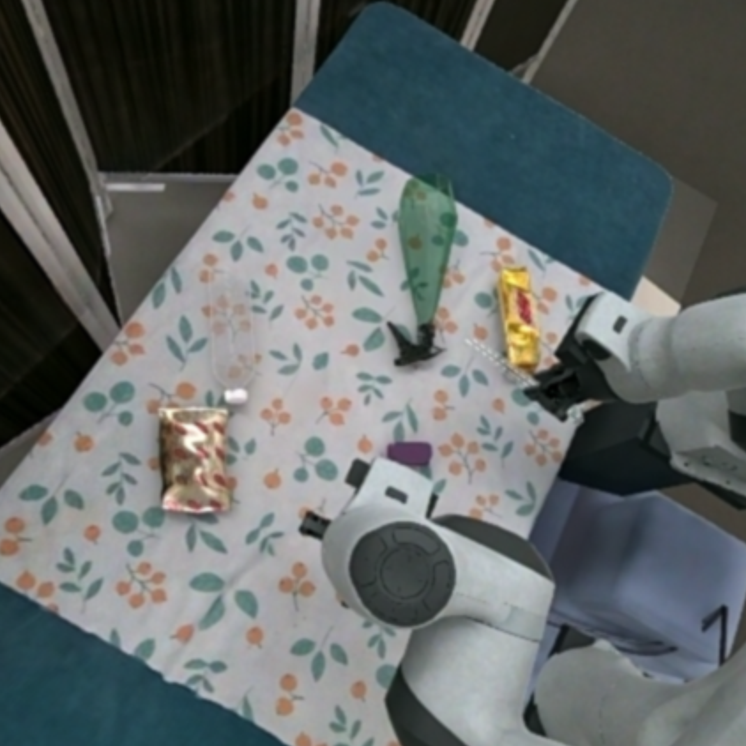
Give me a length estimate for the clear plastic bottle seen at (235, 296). approx. 19.7 cm
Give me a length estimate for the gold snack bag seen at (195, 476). approx. 14.9 cm
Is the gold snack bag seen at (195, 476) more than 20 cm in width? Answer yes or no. no
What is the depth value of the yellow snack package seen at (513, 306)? approx. 97.1 cm
